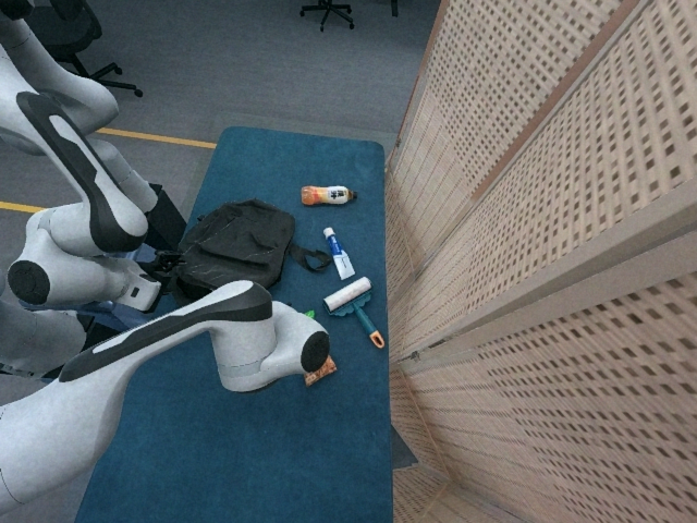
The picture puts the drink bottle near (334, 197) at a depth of 1053 millimetres.
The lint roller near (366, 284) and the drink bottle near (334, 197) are 361 millimetres apart.
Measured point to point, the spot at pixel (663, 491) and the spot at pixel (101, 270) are 924 millimetres apart.
